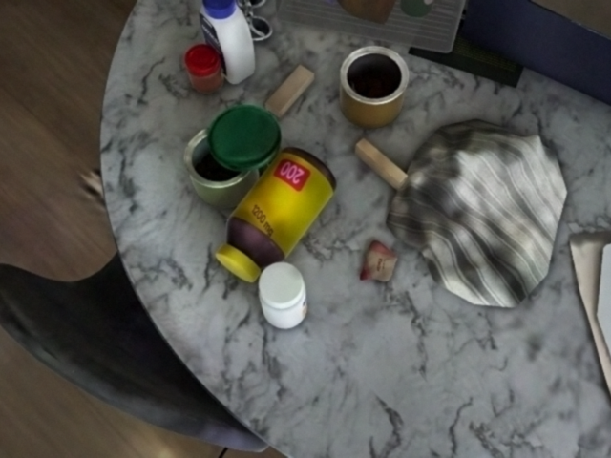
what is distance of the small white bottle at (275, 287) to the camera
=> 75.0 cm
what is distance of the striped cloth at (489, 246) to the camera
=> 84.5 cm
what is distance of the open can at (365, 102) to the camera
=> 87.2 cm
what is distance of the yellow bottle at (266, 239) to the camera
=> 79.4 cm
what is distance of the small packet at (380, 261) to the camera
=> 85.0 cm
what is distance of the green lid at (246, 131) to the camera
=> 85.4 cm
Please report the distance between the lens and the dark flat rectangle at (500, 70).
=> 95.8 cm
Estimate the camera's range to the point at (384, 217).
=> 88.2 cm
